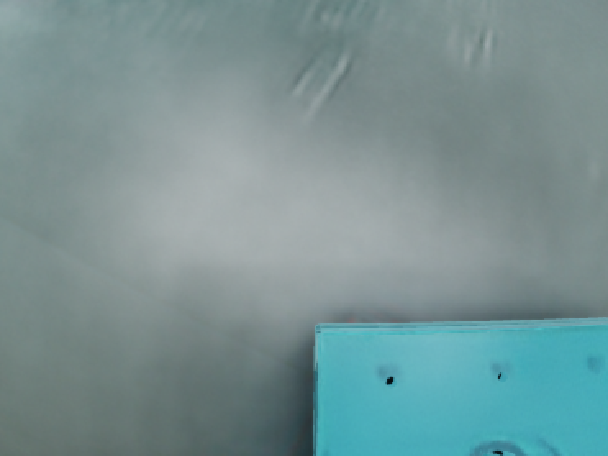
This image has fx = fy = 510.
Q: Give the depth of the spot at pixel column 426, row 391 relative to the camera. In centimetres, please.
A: 12.4 cm
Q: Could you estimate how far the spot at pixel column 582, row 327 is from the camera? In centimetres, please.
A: 12.7 cm
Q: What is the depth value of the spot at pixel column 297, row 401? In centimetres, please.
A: 14.2 cm
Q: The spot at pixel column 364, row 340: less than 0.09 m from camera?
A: No
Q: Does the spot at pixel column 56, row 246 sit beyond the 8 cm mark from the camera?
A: Yes
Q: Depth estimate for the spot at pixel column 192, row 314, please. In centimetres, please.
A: 14.3 cm
